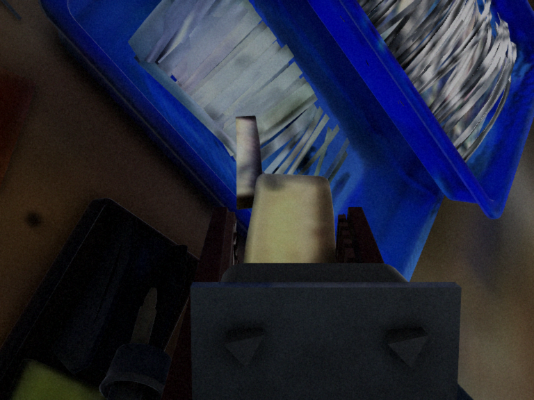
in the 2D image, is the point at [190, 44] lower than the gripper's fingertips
No
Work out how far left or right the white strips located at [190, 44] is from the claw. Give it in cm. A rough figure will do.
Left by 5 cm
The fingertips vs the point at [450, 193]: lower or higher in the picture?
Lower
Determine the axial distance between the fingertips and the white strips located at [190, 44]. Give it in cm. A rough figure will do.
21 cm
